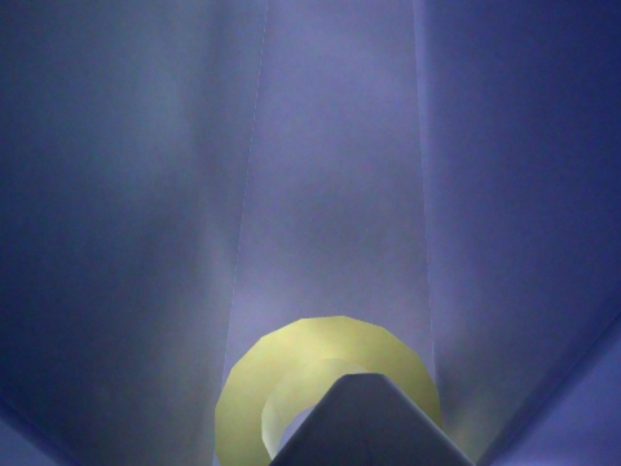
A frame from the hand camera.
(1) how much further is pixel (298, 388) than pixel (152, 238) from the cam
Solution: 2.3 centimeters
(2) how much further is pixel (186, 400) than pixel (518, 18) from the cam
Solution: 2.7 centimeters
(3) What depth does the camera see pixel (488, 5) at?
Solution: 7.4 centimeters
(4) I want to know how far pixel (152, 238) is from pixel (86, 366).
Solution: 1.8 centimeters
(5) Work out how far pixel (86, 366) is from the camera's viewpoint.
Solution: 6.7 centimeters
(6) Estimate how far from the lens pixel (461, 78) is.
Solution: 8.3 centimeters
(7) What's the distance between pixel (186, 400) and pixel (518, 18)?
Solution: 5.0 centimeters
